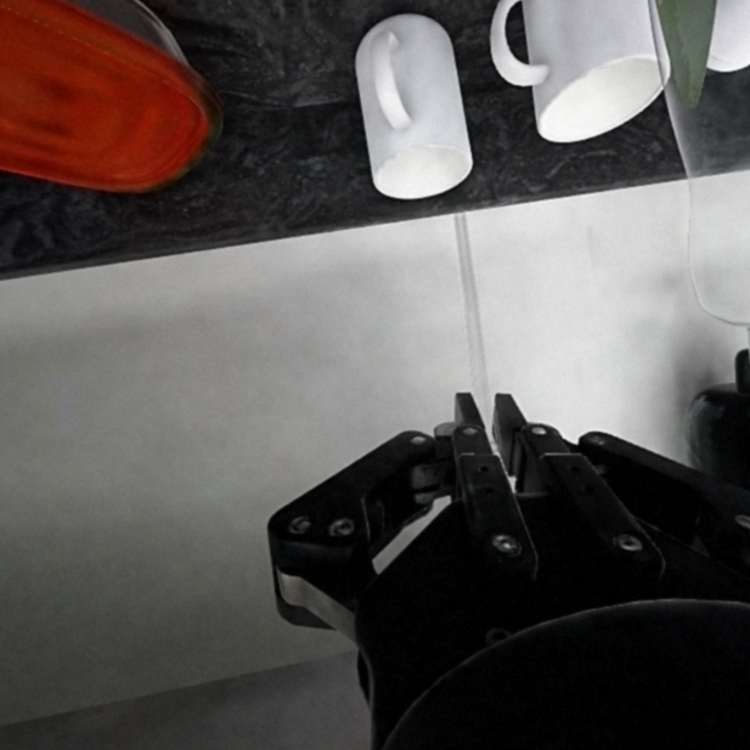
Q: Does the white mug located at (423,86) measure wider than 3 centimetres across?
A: Yes.
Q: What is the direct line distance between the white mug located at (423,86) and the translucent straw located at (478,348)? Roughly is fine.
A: 20 centimetres.
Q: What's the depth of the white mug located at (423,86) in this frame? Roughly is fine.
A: 25 centimetres.
